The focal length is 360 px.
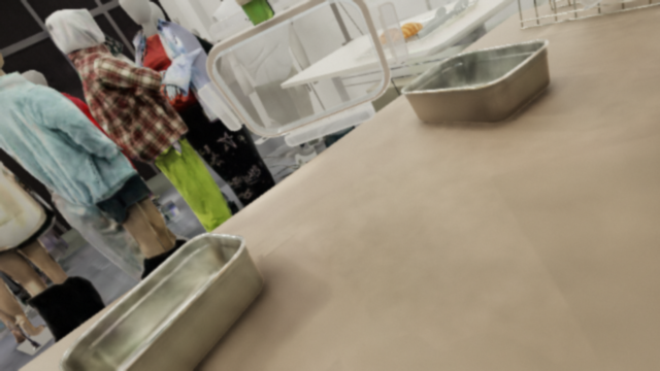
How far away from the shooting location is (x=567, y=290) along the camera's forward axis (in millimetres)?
230

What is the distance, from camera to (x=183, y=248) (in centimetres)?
44.3

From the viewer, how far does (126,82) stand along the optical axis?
198.0 cm

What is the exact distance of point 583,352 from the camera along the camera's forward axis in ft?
0.643

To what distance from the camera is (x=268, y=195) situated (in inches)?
24.51

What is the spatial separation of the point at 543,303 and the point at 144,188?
2171 mm

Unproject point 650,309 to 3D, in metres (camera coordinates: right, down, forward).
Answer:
(0.175, 0.068, 0.198)

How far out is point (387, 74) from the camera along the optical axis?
41.3 centimetres

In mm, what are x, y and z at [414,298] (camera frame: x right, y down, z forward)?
(65, 88, 283)

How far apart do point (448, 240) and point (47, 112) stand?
6.421 ft

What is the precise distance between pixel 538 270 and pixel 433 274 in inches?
2.96

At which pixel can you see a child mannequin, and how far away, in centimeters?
[143, 86], 203.8 centimeters

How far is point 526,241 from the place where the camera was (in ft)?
0.910

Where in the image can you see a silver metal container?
[489, 77]

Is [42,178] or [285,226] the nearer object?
[285,226]

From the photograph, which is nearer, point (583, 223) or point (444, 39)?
point (583, 223)

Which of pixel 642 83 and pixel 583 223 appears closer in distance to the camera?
pixel 583 223

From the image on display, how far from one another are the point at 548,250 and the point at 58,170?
2103 millimetres

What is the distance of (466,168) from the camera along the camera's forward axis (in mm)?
402

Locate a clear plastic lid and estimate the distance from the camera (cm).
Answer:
(303, 76), 41.8 cm
